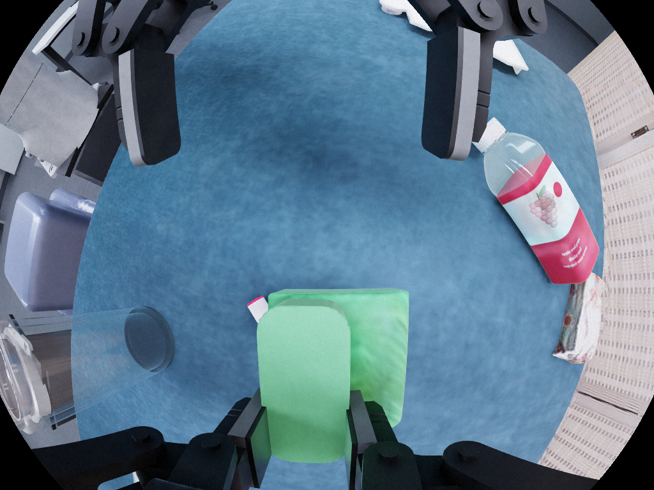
is the plastic bottle at (556, 208) further away than 30cm from cam
(a) Yes
(b) No
Answer: b
is point (335, 365) further away than 8.7cm from cam
(a) Yes
(b) No
Answer: b
is the green block at (303, 328) further away than 10cm from cam
(a) Yes
(b) No
Answer: b
is the clear cylinder at (136, 345) further away than 27cm from cam
(a) Yes
(b) No
Answer: b
is point (324, 460) further away than 4cm from cam
(a) No
(b) Yes
Answer: b
is point (327, 330) further away than 10cm from cam
(a) No
(b) Yes
Answer: a
